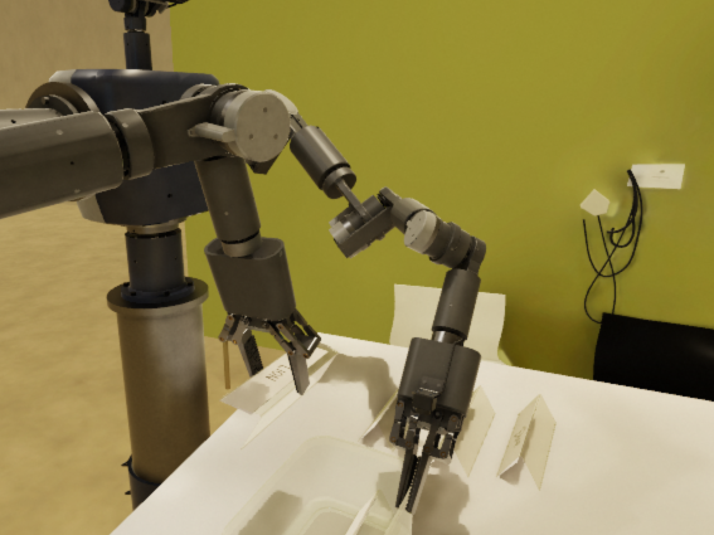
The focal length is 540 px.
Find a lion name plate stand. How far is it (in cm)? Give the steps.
Position in the image: (268, 392)
Edge pixels: (247, 379), (276, 418)
Apparent size = sqrt((276 - 247)**2 + (418 - 379)**2) = 49 px
True size ~ 6.1 cm
Depth = focal length * true size / apparent size = 540 * 6.1 / 49 = 67.2 cm
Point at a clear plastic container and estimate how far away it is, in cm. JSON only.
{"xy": [286, 534], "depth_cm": 71.1}
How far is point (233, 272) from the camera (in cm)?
57.5
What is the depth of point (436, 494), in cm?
78.1
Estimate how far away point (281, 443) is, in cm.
90.0
